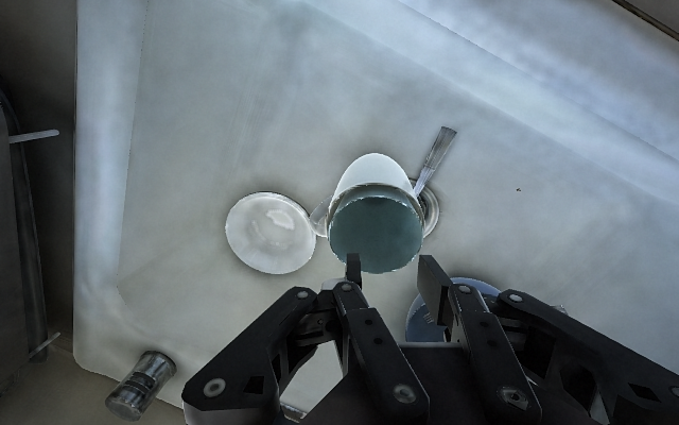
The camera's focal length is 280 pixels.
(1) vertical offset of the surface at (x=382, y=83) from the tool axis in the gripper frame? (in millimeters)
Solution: Up: 141 millimeters.
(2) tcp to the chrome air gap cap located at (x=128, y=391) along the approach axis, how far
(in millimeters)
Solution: Approx. 81 millimeters.
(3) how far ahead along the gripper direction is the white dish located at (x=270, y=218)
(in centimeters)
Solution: Approx. 27.3 centimeters.
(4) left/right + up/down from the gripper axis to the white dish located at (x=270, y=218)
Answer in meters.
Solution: Left: 0.139 meters and down: 0.046 meters.
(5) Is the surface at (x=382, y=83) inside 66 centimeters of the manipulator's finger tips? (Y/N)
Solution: Y.
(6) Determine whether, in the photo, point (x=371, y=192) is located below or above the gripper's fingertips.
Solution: Above.
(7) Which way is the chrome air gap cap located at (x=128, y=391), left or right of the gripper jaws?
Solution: Left.
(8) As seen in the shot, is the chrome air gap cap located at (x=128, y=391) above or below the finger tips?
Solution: Below.
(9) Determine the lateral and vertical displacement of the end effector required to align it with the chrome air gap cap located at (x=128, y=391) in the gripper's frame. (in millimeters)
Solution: Left: 248 millimeters and down: 179 millimeters.
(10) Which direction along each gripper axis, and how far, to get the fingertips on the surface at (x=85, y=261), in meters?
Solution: Left: 0.276 meters, down: 0.041 meters and forward: 0.097 meters.
